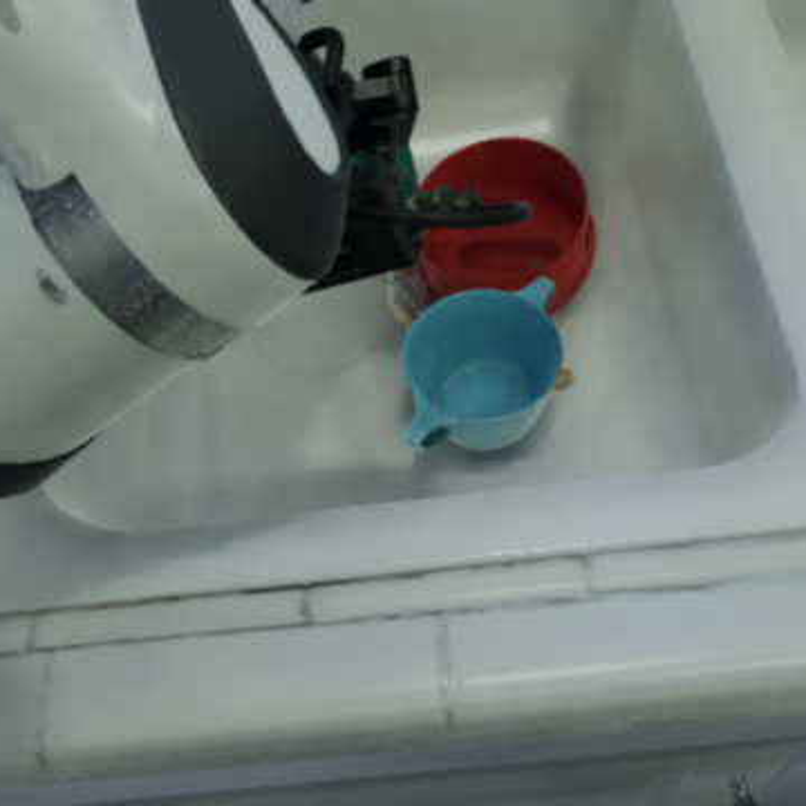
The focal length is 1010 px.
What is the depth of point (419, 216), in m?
0.331
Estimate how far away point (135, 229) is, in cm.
27.2
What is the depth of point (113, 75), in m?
0.265
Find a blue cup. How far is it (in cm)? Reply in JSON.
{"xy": [507, 379], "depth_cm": 67.3}
